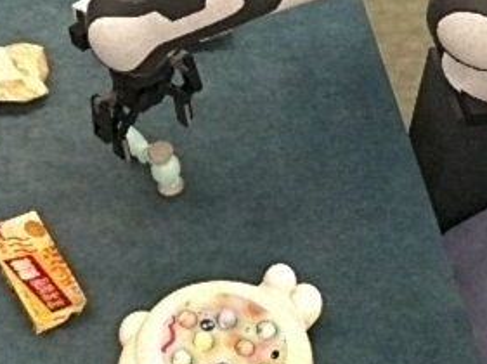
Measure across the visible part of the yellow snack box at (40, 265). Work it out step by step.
Physical size ≈ 7.3 cm
Edges: (7, 285), (59, 254)
Size in the image = sqrt((59 - 7)^2 + (285 - 254)^2) = 61 px
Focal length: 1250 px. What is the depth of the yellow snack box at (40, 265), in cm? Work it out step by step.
Distance from the camera = focal length * physical size / size in the image = 1250 * 7.3 / 61 = 149.6 cm
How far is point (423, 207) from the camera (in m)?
1.594
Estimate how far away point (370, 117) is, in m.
1.706
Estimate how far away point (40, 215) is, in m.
1.594
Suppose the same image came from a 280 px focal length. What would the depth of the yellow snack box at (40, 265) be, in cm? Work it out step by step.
Distance from the camera = focal length * physical size / size in the image = 280 * 7.3 / 61 = 33.5 cm
